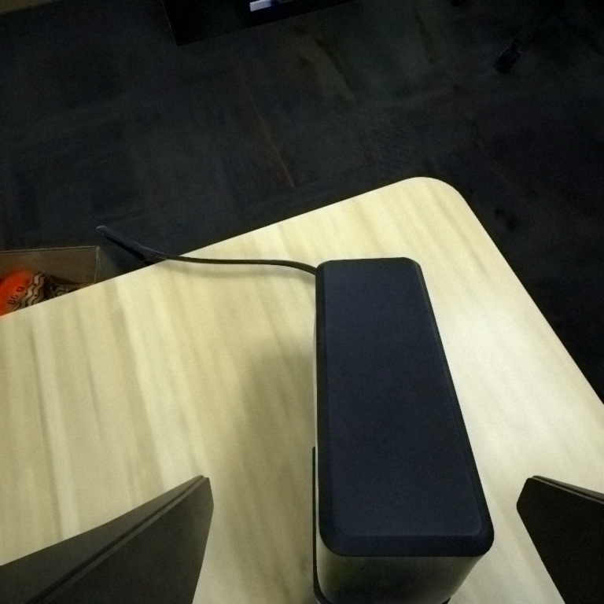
Any idea how far pixel [540, 242] is from the black power adapter at [421, 549]?
Answer:
1.28 m
closest to cam between pixel [57, 150] and the black power adapter at [421, 549]?
Answer:
the black power adapter at [421, 549]
Pixel [545, 55] is how far from pixel [143, 185]?
Answer:
1.45 m
Give an estimate of the distance between pixel [543, 235] and pixel [57, 150].
Answer:
1.51 m
Tell me how far it is between pixel [587, 204] and pixel [521, 147].
Answer:
0.26 m
how far away is pixel [545, 55] from the camera in this shot
Answer:
1.42 m
Pixel [143, 185] — depth?
Answer:
1.24 m
Range to pixel [521, 147]?
Answer:
1.27 m
